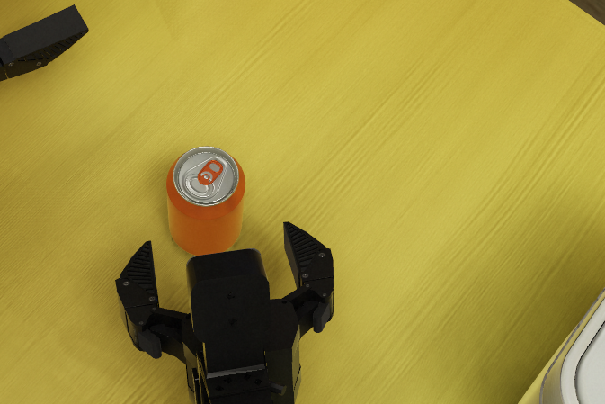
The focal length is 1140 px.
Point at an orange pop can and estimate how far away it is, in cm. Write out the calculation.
Position in the image: (207, 173)
Opposite edges: (167, 200), (244, 200)
Size in the image = 244 - 167 = 77 px
True size ≈ 6.4 cm
Depth = focal length · true size / size in the image = 1140 · 6.4 / 77 = 94.8 cm
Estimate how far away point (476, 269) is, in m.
1.064
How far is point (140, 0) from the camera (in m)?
1.143
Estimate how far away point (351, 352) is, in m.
1.014
